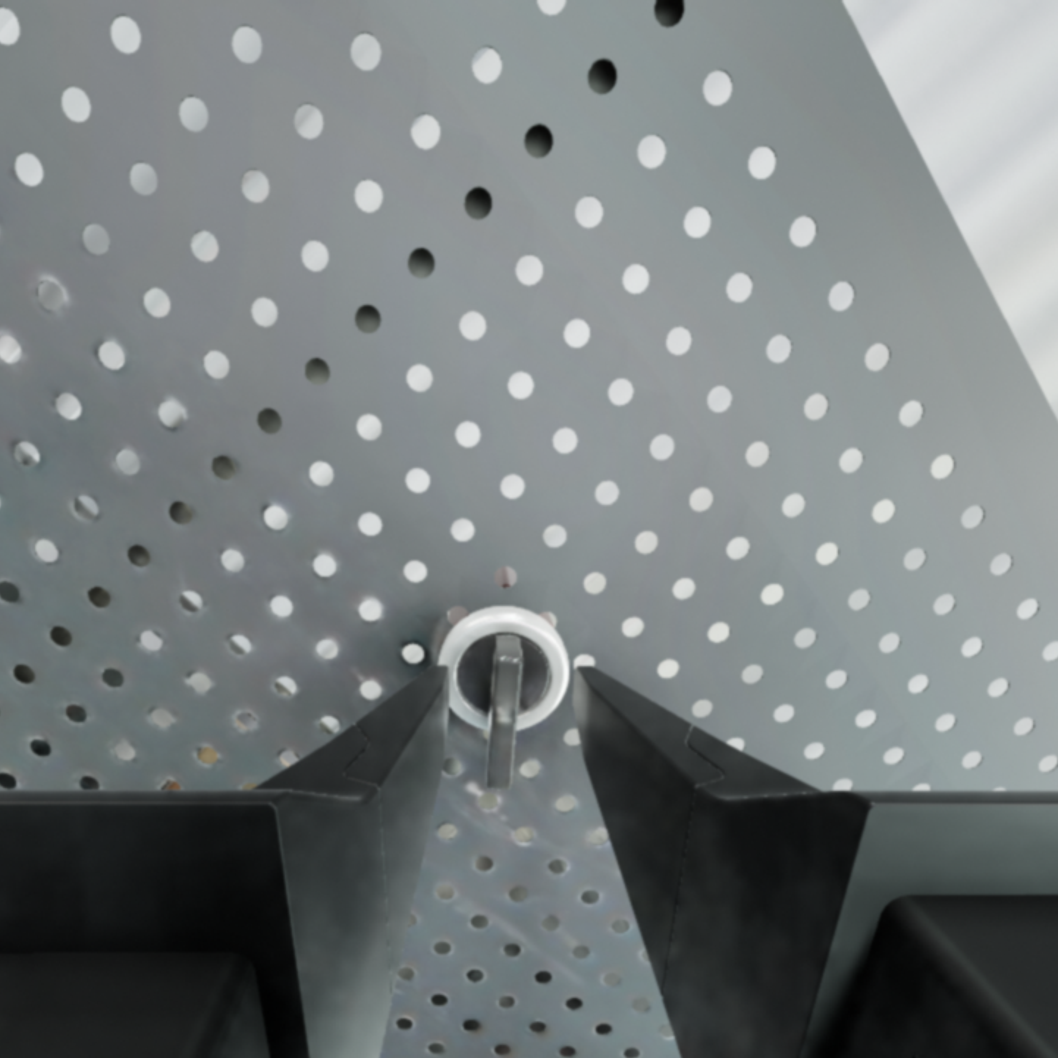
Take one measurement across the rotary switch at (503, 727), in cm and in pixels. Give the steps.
Actual size ≈ 3.7 cm
Edges: (503, 632), (503, 789)
Size in the image = 789 - 632 = 157 px
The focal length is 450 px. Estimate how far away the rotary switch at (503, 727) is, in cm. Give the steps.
Depth = focal length · actual size / size in the image = 450 · 3.7 / 157 = 10.6 cm
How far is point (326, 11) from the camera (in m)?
0.083
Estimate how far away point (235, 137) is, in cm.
8.8
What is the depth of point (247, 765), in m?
0.125
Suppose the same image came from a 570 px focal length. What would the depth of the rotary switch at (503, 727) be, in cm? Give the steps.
Depth = focal length · actual size / size in the image = 570 · 3.7 / 157 = 13.4 cm
